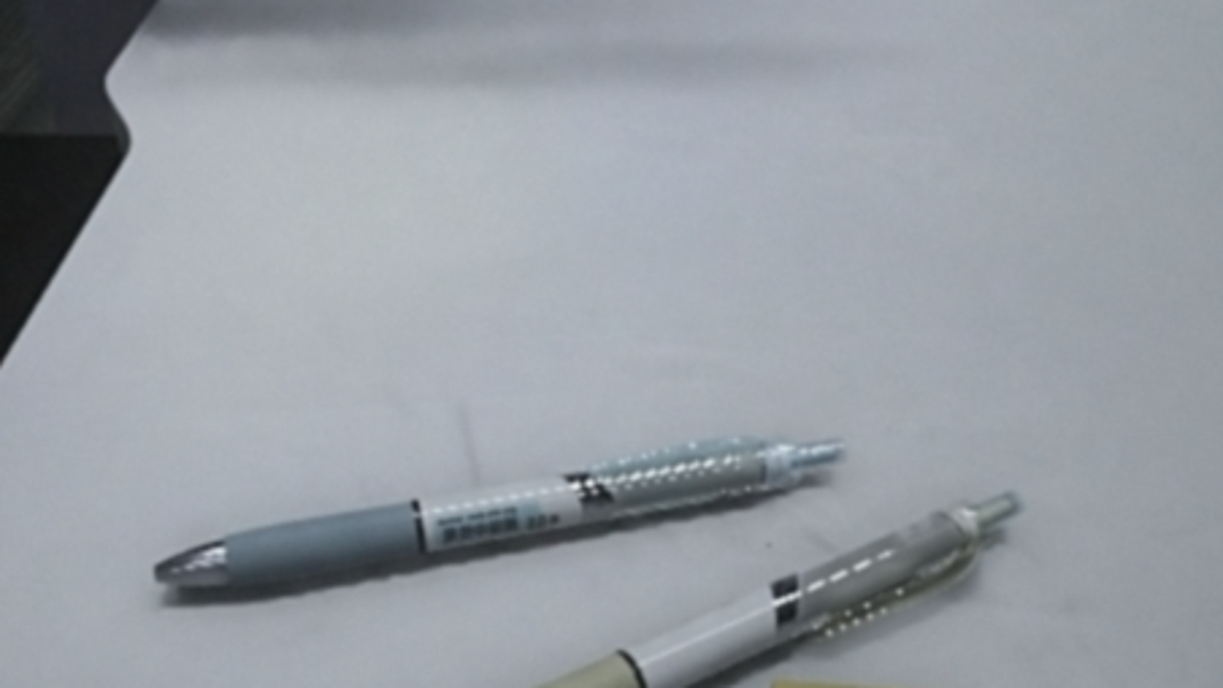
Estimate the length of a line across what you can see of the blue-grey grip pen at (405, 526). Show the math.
Real size ~ 15.0 cm
Endpoints: (154, 574), (846, 444)
Apparent size = sqrt((846 - 154)**2 + (574 - 444)**2) = 704 px
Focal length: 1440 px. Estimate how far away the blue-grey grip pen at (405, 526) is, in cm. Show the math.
Depth = focal length * real size / apparent size = 1440 * 15.0 / 704 = 30.7 cm
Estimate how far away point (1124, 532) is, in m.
0.306
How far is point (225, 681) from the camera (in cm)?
28.0
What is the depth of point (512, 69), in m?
0.499
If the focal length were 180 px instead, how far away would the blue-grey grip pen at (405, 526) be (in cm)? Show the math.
Depth = focal length * real size / apparent size = 180 * 15.0 / 704 = 3.8 cm
